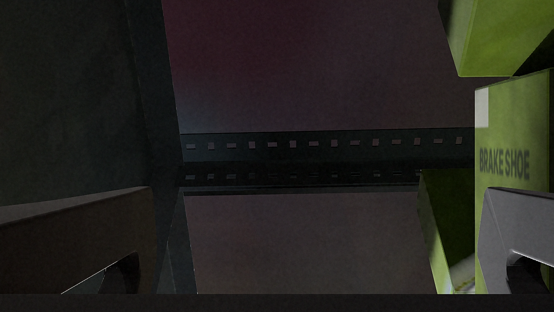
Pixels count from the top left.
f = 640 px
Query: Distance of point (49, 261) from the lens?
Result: Point (49, 261) sits about 7 cm away.
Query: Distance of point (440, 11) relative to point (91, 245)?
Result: I'd say 35 cm.
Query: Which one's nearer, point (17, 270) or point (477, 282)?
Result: Point (17, 270), I think.
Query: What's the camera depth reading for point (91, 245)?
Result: That's 8 cm.
